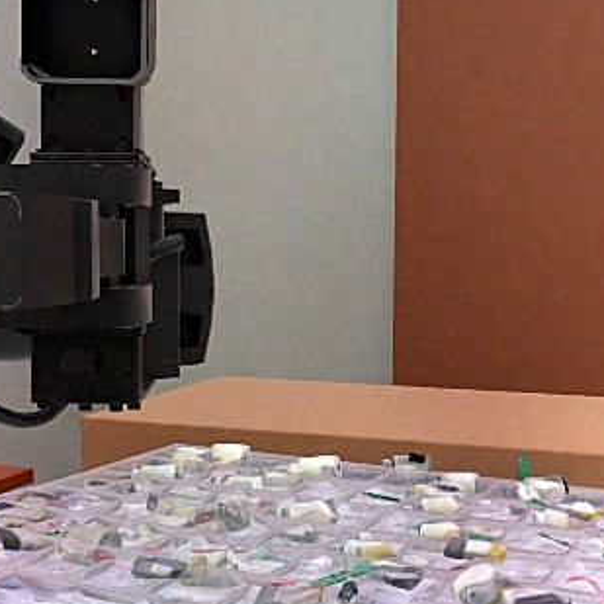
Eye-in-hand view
> How far does the clear-lidded tray near column 409, row 563 lie from the point of view of this shot (cm)? Roughly is fine. Reply in plain English.
It's 53 centimetres away.
> How much distance separates the camera from the spot at column 77, row 530 (cm)? Roughly is fine. Reply in plain English.
Maybe 53 centimetres.
> Please report the distance between the lens and the spot at column 126, row 120. In cm, please. Roughly is fine. Reply in plain English.
Depth: 40 centimetres.
> distance camera the spot at column 63, row 247
In cm, please. Roughly is fine. Reply in plain English.
25 centimetres from the camera.
> Depth of the spot at column 352, row 454 minus depth of the spot at column 77, row 172 (cm)? Roughly is fine. Reply in plain English.
That's about 110 centimetres.
